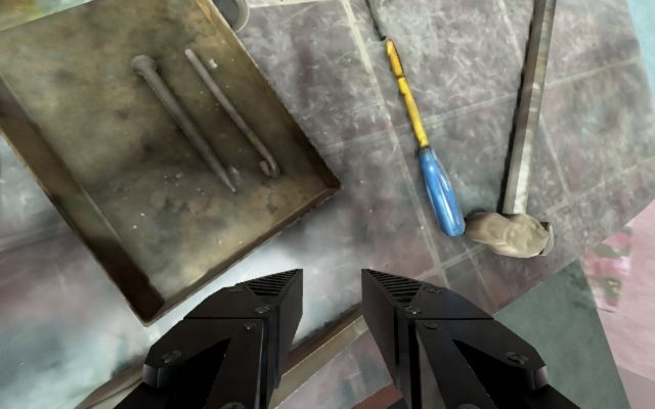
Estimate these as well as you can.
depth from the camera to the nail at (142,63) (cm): 16
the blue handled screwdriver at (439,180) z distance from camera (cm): 21
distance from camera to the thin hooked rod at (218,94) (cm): 18
